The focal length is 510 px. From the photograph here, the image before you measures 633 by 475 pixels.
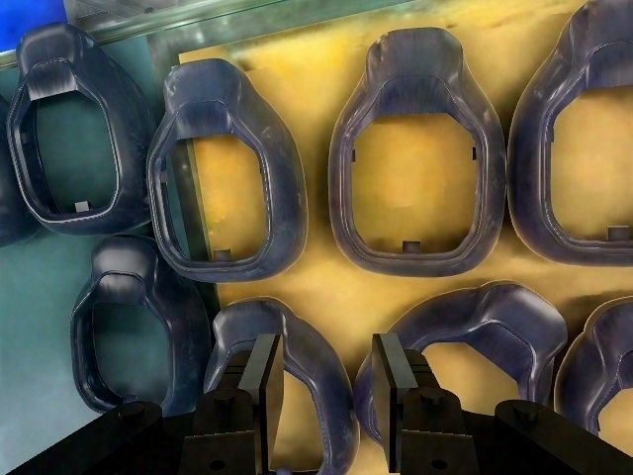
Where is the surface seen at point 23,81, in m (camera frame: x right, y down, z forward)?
(-0.166, -0.088, 0.290)

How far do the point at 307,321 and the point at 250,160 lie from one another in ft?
0.325

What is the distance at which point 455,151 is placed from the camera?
265mm

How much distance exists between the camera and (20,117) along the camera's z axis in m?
0.295

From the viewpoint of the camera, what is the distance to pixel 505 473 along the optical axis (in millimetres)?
102

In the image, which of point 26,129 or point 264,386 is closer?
point 264,386

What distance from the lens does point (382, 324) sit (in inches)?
11.54

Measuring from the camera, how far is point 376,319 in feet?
0.962

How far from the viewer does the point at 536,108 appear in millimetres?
228

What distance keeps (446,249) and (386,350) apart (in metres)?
0.148

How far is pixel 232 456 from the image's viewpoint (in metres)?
0.084

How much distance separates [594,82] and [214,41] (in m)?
0.193

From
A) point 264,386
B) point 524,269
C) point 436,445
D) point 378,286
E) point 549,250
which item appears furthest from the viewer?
point 378,286

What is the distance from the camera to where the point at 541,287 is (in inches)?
10.55

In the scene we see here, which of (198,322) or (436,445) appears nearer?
(436,445)

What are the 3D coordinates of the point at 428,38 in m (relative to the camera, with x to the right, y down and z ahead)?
(0.052, -0.092, 0.237)

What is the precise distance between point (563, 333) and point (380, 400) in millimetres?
151
